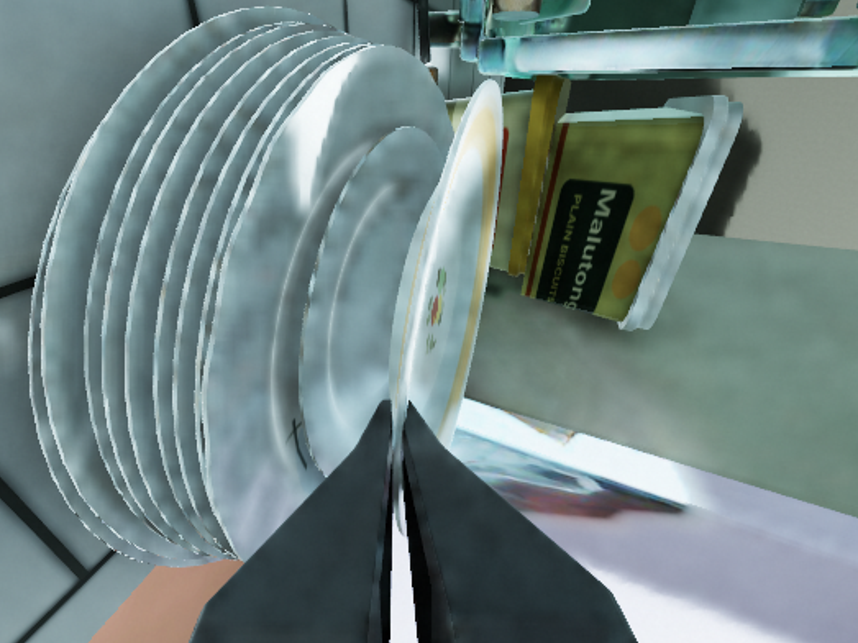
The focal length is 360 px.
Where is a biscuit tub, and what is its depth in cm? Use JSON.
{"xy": [622, 212], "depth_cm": 31.6}
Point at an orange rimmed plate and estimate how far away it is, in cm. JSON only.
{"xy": [437, 278], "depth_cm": 17.5}
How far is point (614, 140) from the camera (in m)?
0.30
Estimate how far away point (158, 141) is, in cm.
8.6
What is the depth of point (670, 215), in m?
0.30
